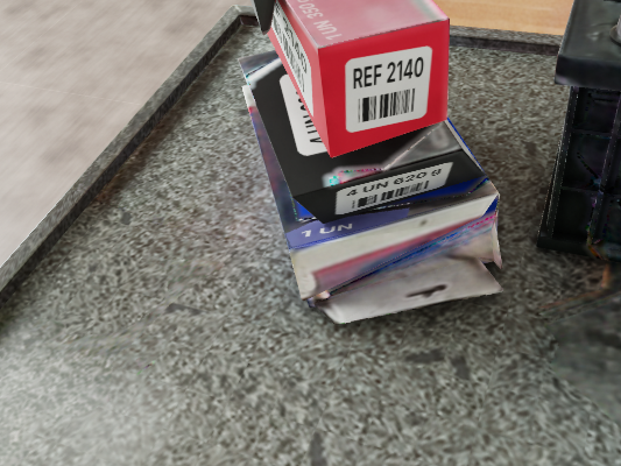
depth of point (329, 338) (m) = 0.463
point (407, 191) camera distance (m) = 0.452
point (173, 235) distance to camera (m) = 0.545
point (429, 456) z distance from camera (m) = 0.400
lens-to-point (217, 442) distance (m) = 0.420
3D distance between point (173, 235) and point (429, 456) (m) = 0.253
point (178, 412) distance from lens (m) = 0.436
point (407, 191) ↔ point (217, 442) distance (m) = 0.189
